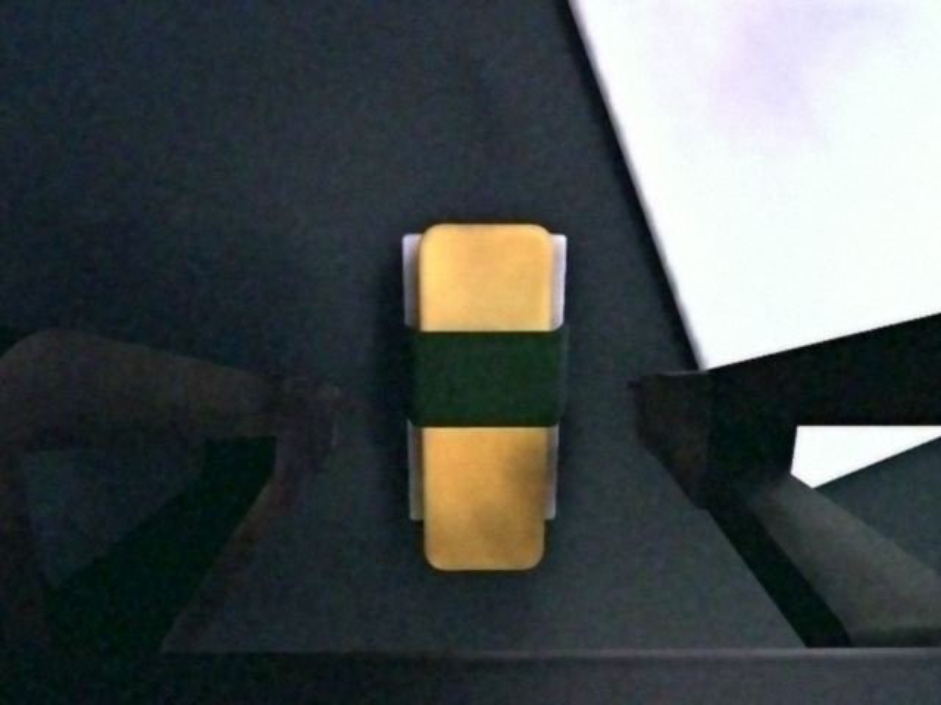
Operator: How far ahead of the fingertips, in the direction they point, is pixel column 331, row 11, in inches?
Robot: Approx. 1.0 inches
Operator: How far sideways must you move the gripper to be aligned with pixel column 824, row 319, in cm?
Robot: Right 8.8 centimeters
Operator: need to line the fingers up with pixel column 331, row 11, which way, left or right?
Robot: Left
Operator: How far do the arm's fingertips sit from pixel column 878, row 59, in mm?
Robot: Approx. 120 millimeters
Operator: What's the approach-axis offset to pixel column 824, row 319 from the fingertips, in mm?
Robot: Approx. 21 millimeters
